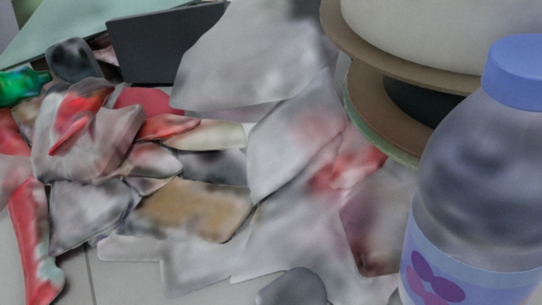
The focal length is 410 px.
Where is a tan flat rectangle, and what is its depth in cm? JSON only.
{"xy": [211, 212], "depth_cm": 29.5}
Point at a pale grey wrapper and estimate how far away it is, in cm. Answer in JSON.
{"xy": [134, 250], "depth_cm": 28.9}
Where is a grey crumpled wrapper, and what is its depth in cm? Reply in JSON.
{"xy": [93, 206], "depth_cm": 29.6}
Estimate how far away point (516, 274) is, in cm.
16.9
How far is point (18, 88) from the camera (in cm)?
38.2
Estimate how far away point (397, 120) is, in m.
0.276
